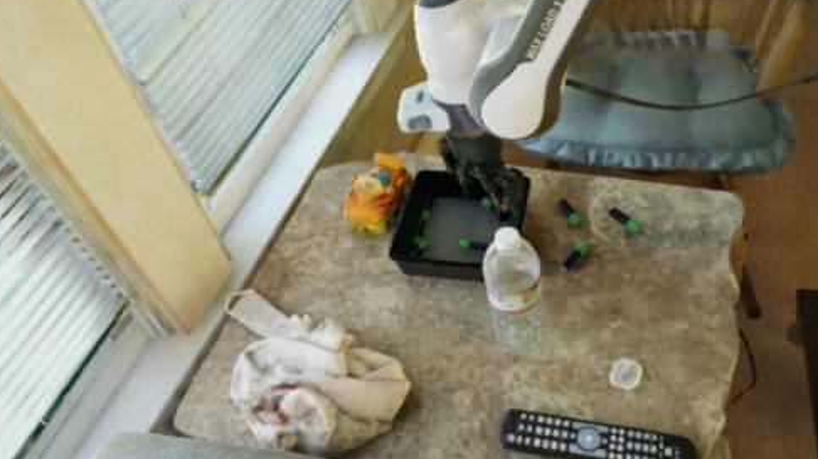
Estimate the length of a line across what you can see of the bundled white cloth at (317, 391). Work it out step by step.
True size ≈ 20.3 cm
Endpoints: (237, 361), (393, 420)
Apparent size = √((393 − 237)² + (420 − 361)²) = 167 px
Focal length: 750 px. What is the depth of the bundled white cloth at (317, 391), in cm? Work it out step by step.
Distance = focal length × true size / apparent size = 750 × 20.3 / 167 = 91.2 cm
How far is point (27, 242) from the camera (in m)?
0.855
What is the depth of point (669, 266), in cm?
99.1
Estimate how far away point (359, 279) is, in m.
1.049
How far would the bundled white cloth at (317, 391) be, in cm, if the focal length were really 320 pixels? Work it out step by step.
Distance = focal length × true size / apparent size = 320 × 20.3 / 167 = 38.9 cm
